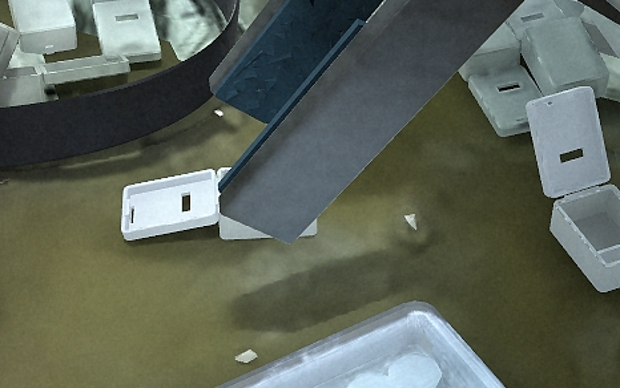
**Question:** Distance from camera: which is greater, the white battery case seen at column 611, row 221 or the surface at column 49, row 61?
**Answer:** the surface at column 49, row 61

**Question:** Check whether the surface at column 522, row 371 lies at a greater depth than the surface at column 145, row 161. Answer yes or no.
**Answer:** no

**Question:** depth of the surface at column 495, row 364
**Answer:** about 33 cm

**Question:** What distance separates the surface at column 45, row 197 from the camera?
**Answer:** about 38 cm

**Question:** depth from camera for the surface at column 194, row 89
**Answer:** about 39 cm

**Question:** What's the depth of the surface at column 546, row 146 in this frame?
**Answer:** about 36 cm

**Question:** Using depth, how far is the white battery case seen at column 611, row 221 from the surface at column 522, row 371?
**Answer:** about 6 cm

